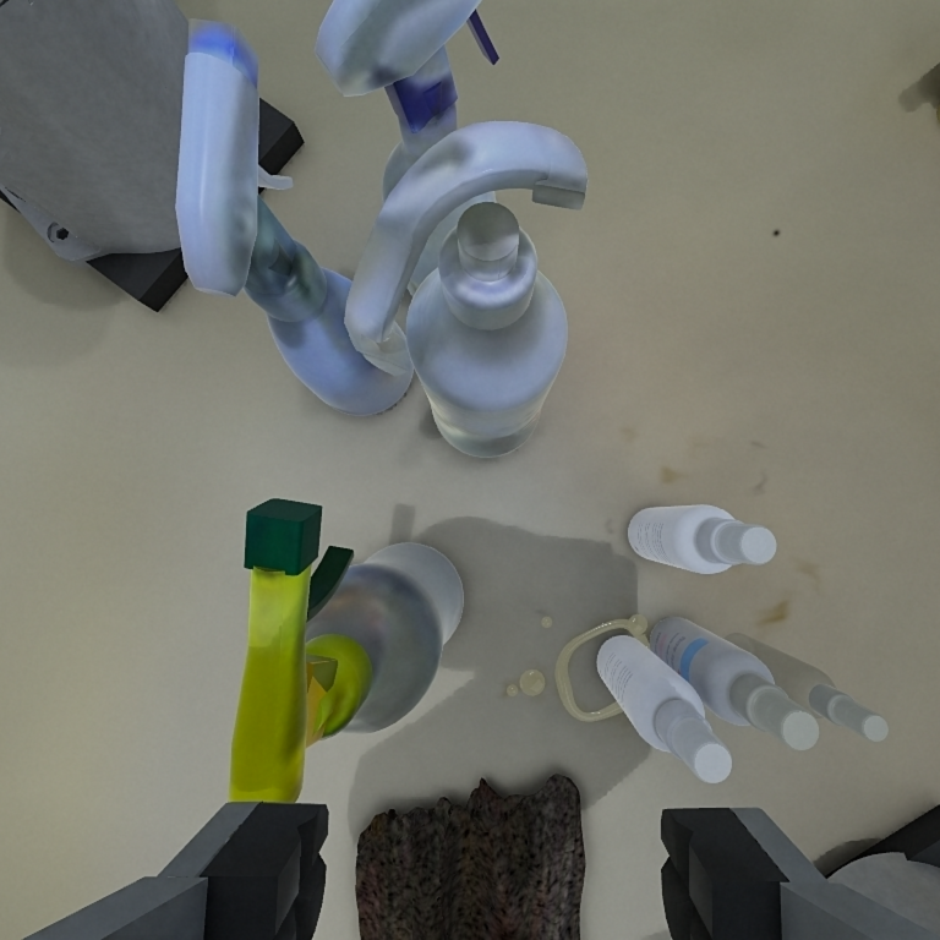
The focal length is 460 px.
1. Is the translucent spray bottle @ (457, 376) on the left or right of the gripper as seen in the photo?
In this image, the translucent spray bottle @ (457, 376) sits on the gripper's left.
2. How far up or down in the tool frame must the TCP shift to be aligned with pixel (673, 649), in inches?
The up/down offset of pixel (673, 649) from the tool axis, in the gripper's own frame, is 1.2 inches down.
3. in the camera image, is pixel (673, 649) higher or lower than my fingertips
Pixel (673, 649) is higher in the camera image.
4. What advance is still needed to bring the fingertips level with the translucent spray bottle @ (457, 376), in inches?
Moving straight along its axis, the tool tip reaches the level of the translucent spray bottle @ (457, 376) after 4.1 inches.
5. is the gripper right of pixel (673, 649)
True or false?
false
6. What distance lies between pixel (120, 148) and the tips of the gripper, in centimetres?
The distance separating pixel (120, 148) from the fingertips is 37.3 centimetres.
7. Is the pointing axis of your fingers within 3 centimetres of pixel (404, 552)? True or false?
false
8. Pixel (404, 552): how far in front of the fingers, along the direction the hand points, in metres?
Moving straight along its axis, the tool tip reaches the level of pixel (404, 552) after 0.213 metres.
